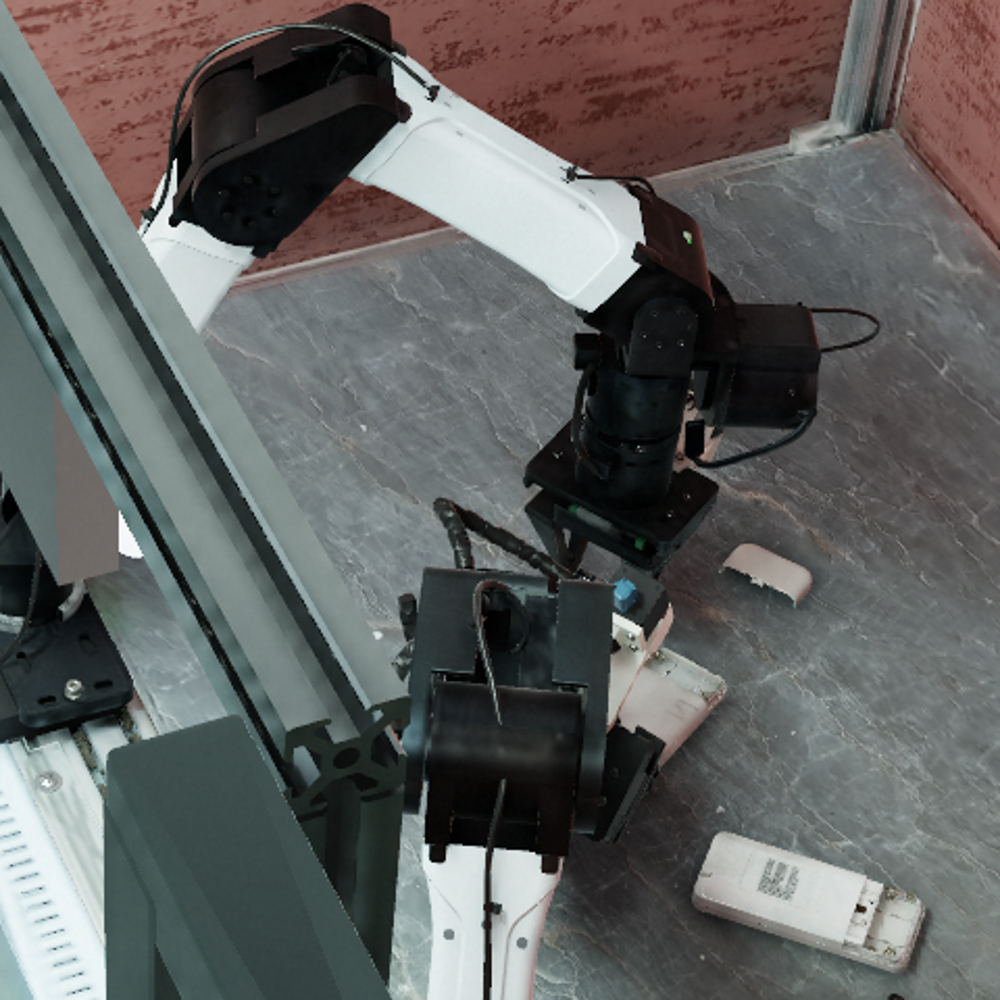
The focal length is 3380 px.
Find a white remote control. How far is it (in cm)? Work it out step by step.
Location: (807, 898)
Opposite edges: (702, 867), (916, 936)
Apparent size = sqrt((916 - 702)^2 + (936 - 867)^2) = 225 px
Real size ≈ 12.7 cm
Depth = focal length * real size / apparent size = 3380 * 12.7 / 225 = 190.8 cm
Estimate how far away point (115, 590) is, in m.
2.117
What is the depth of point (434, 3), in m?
2.307
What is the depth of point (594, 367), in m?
1.945
